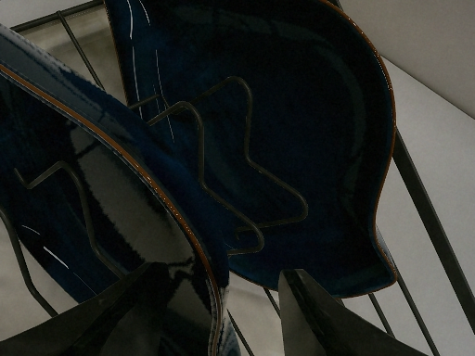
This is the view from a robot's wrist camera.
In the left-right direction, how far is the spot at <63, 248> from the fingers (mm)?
96 millimetres to the left
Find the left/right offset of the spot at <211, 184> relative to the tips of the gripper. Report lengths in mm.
14 millimetres to the left
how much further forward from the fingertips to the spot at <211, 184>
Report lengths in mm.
106 millimetres
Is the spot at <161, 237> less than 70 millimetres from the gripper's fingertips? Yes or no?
Yes
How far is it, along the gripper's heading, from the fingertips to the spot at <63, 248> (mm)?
57 millimetres
